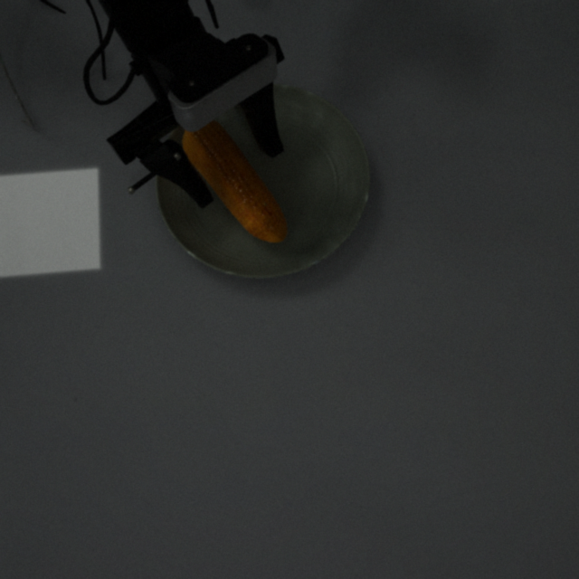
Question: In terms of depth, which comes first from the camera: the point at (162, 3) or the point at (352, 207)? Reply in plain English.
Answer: Of the point at (162, 3) and the point at (352, 207), the one in front from the camera's view is the point at (162, 3).

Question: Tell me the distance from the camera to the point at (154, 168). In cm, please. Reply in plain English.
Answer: The camera is separated from the point at (154, 168) by 50.4 centimeters.

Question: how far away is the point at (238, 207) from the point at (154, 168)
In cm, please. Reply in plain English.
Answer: The Euclidean distance from the point at (154, 168) to the point at (238, 207) measures 8.3 centimeters.

